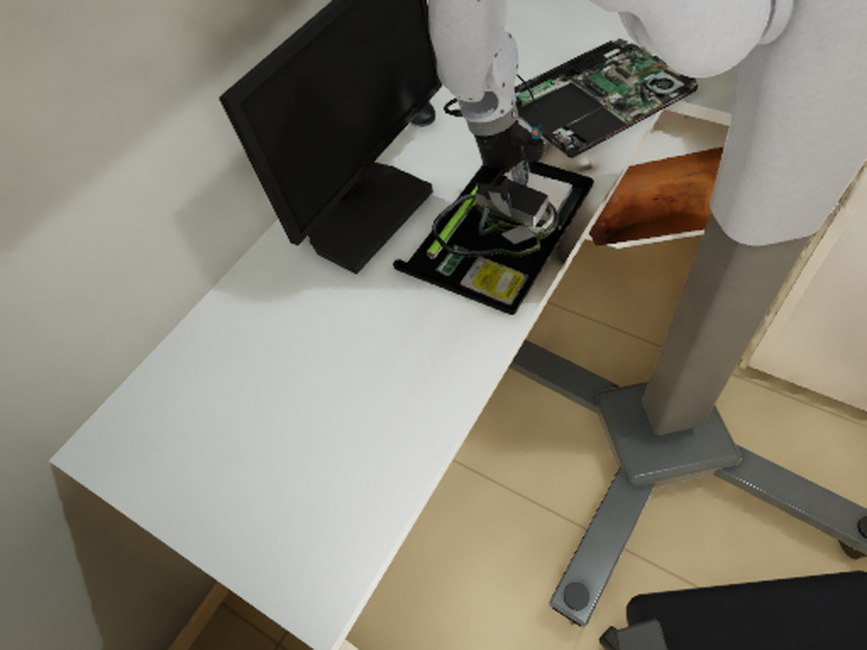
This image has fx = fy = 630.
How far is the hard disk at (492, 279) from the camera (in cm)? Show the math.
Physical size ~ 9.5 cm
Edge pixels: (469, 270), (519, 291)
Size in pixels = sqrt((519 - 469)**2 + (291 - 270)**2) = 54 px
Distance = focal length * physical size / size in pixels = 630 * 9.5 / 54 = 110.8 cm
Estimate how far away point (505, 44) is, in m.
0.845
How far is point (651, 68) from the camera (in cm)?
132.5
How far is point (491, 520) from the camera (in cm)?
161.5
